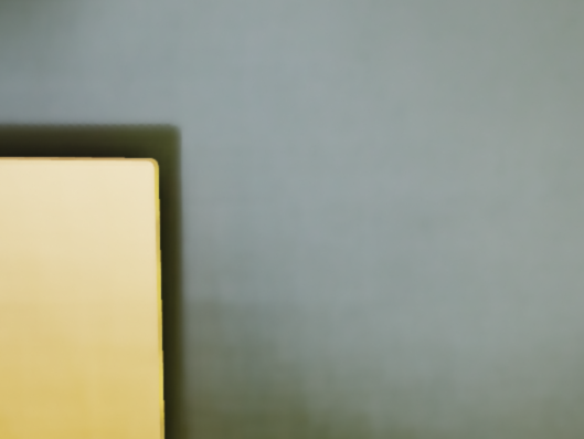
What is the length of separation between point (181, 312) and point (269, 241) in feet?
0.06

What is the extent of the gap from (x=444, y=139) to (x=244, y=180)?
0.105 feet

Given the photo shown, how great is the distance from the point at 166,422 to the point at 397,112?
6.4 cm

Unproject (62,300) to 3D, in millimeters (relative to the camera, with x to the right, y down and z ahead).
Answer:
(-35, 12, 152)

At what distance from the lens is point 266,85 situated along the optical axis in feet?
0.51

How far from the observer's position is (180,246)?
0.526ft

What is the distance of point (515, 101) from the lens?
0.499 ft

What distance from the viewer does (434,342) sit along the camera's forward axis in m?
0.16

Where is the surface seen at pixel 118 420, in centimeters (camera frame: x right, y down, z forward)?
(-2.7, 3.1, 15.4)

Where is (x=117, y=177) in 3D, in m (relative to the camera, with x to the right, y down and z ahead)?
(-0.026, -0.006, 0.149)

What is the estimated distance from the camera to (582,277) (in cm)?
15.5

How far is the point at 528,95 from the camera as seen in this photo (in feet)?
0.50

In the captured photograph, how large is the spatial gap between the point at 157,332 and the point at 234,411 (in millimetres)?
22

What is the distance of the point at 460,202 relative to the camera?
0.15 metres

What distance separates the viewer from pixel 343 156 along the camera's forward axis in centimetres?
15.6

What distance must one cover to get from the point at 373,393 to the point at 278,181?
0.04m

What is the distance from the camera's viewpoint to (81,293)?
0.498 ft

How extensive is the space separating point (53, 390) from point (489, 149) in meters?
0.08
